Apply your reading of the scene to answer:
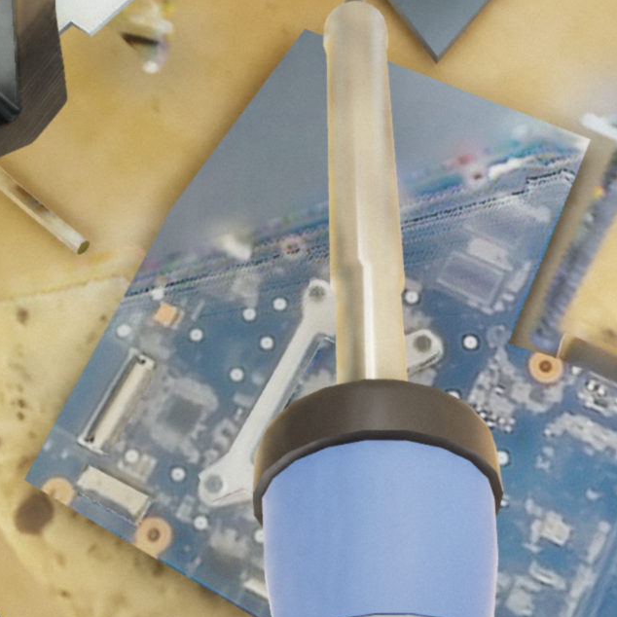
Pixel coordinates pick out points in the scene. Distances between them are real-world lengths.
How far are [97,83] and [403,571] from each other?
223mm

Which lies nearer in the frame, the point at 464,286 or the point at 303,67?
the point at 464,286

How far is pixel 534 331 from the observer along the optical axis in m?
0.256

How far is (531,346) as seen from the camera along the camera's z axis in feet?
0.836

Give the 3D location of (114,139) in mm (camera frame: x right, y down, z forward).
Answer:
(-51, -44, 281)

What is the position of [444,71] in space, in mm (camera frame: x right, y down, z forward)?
(37, -64, 283)

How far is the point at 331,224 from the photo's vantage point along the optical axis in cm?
13.6

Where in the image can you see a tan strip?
[44, 218]

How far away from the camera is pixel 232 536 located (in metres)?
0.235

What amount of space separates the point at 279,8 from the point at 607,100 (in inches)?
3.65

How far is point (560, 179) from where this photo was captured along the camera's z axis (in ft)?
0.855

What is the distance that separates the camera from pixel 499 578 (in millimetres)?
229

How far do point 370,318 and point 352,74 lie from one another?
4.8 cm

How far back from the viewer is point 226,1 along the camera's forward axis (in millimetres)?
294

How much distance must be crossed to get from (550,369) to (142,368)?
97 millimetres

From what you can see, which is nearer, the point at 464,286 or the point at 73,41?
the point at 464,286

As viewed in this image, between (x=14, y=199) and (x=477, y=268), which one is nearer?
(x=477, y=268)

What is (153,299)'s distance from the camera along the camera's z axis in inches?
10.05
